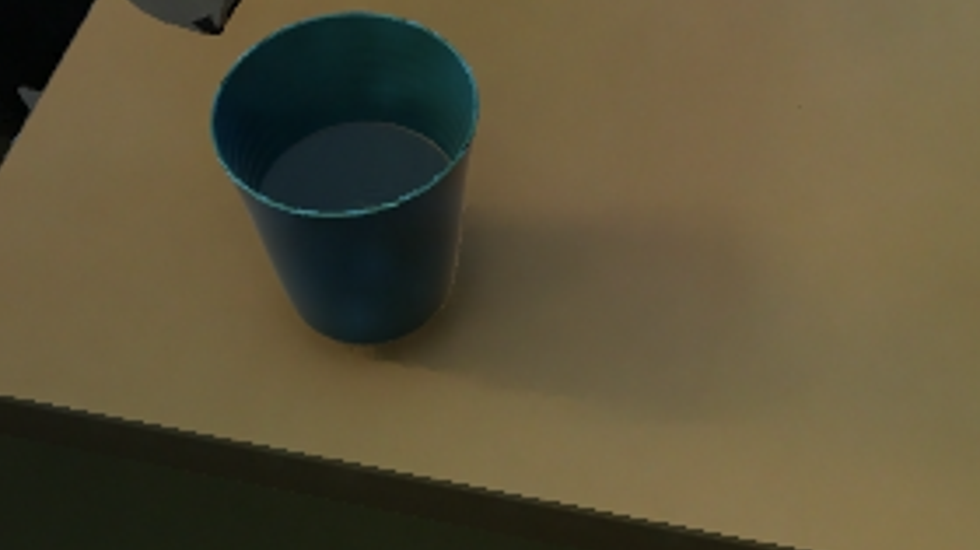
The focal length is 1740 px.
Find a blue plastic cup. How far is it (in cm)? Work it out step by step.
Position in the image: (390, 148)
Opposite edges: (300, 21), (440, 311)
Span in the image = √((440 − 300)² + (311 − 21)²) = 322 px
Actual span ≈ 10.0 cm
Depth = focal length × actual span ÷ span in the image = 1740 × 10.0 ÷ 322 = 54.0 cm
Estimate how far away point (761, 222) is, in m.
0.57
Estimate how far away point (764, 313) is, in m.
0.55
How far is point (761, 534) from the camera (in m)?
0.50
